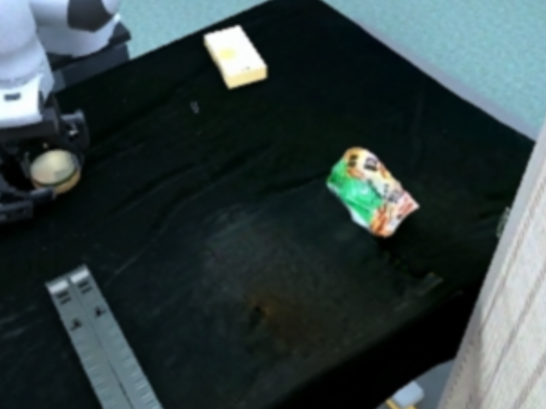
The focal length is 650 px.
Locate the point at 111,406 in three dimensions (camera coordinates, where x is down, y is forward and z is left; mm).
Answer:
(236, 752, 188)

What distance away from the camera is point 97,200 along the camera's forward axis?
98.8 centimetres

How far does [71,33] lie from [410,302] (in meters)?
0.78

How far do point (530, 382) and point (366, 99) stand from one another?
1.887 ft

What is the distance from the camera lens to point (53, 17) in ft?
2.74

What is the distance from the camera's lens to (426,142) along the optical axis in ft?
3.47

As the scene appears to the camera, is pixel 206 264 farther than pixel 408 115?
No

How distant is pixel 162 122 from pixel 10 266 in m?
0.35

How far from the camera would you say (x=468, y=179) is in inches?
39.55

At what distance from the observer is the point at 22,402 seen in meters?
0.78

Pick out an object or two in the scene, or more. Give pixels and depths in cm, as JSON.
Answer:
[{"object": "pale yellow box", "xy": [226, 55], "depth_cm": 118.2}, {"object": "round lid", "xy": [50, 173], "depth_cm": 99.2}]

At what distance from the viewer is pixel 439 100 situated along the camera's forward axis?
1.12m

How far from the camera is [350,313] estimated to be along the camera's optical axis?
85.0 centimetres

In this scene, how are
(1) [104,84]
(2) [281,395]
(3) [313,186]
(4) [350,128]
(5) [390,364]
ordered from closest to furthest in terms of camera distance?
(2) [281,395] < (5) [390,364] < (3) [313,186] < (4) [350,128] < (1) [104,84]

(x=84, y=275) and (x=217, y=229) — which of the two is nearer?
(x=84, y=275)

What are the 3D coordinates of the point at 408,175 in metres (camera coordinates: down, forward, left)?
(-0.044, 1.012, -0.205)

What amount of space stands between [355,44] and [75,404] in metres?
0.81

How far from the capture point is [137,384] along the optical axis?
770 millimetres
